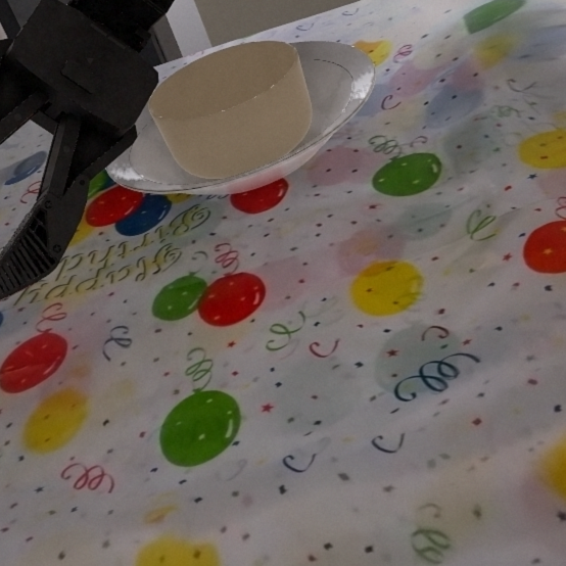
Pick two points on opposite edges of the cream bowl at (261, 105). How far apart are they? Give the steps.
Physical size ~ 10.1 cm
Edges: (161, 134), (306, 86)
Apparent size = sqrt((306 - 161)**2 + (134 - 86)**2) = 153 px
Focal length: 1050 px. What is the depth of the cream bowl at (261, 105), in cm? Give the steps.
Distance from the camera = focal length * physical size / apparent size = 1050 * 10.1 / 153 = 69.3 cm
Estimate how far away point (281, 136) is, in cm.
68.3
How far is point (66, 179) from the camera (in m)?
0.585
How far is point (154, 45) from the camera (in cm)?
108.3
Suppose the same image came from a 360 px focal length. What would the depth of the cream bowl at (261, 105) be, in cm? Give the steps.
Distance from the camera = focal length * physical size / apparent size = 360 * 10.1 / 153 = 23.8 cm
